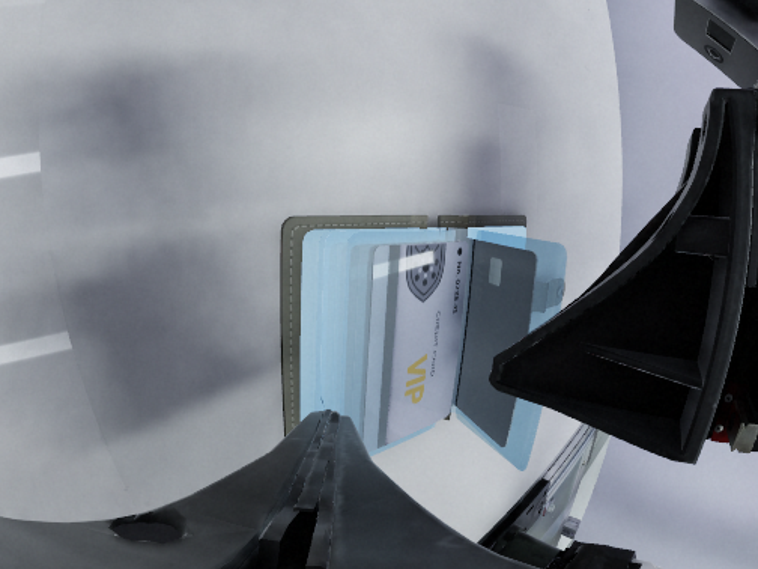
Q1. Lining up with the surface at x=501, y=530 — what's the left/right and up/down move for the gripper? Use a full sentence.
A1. The end effector points straight at the surface at x=501, y=530 after shifting 14.6 cm right and 31.0 cm down.

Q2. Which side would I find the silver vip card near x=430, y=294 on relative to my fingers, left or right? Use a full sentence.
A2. Relative to the gripper, the silver vip card near x=430, y=294 is on the right.

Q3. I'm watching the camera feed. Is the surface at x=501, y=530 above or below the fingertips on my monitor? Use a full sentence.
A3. In the camera image, the surface at x=501, y=530 is below the fingertips.

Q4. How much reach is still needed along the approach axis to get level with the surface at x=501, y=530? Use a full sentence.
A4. Along the tool axis, the surface at x=501, y=530 sits beyond the tool tip by 5.3 cm.

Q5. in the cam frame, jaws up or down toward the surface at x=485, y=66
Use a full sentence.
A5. In my own camera frame, to point at the surface at x=485, y=66 I have to go up.

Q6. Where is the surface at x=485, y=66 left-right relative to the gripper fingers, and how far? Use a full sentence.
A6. In the left-right direction, the surface at x=485, y=66 is displaced from the claw by 7.6 cm right.

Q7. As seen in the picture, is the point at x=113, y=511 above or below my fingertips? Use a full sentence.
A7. In the picture, the point at x=113, y=511 is below the fingertips.

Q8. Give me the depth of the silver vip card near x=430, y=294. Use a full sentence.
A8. From the lens, the silver vip card near x=430, y=294 is about 15.8 cm away.

